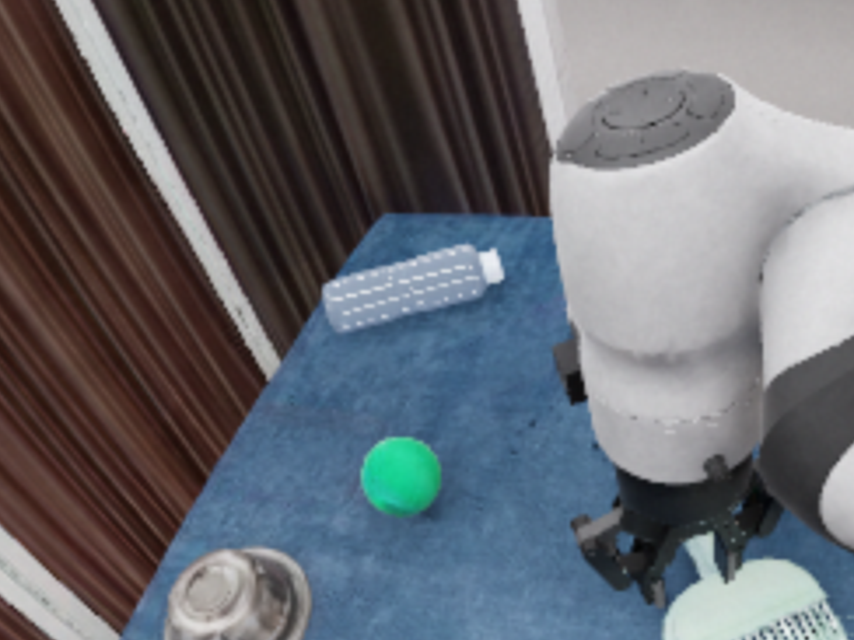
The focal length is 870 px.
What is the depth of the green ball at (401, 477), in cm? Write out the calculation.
Physical size: about 6.3 cm
Opposite edges: (360, 477), (441, 477)
Size in pixels = 441 - 360 = 81 px
Distance = focal length * physical size / size in pixels = 870 * 6.3 / 81 = 67.7 cm
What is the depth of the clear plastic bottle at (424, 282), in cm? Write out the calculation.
Physical size: about 16.0 cm
Opposite edges: (325, 310), (482, 267)
Size in pixels = sqrt((482 - 325)^2 + (310 - 267)^2) = 163 px
Distance = focal length * physical size / size in pixels = 870 * 16.0 / 163 = 85.4 cm
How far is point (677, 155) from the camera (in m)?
0.28
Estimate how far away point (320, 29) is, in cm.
82.6
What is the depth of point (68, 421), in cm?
87.5
